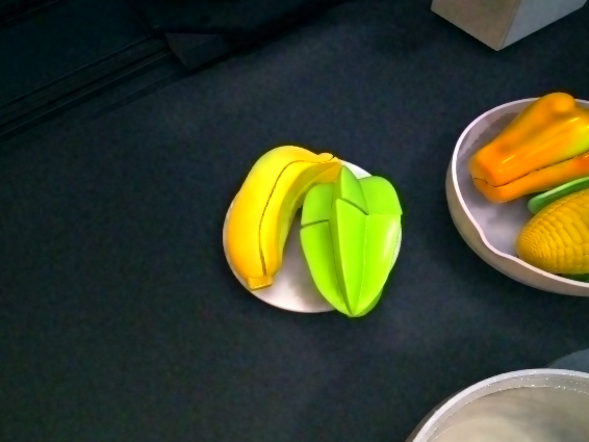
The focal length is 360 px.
(1) Which has the larger depth value, the green toy @ (348,264) or point (452,223)?
Solution: Farther: point (452,223)
(2) Which is farther out, the yellow orange toy food @ (571,166) or point (233,58)?
Solution: Point (233,58), by depth.
(3) Checking: how far is the yellow toy fruit @ (266,192) from my camera right now?
Solution: The yellow toy fruit @ (266,192) sits about 7.1 inches away.
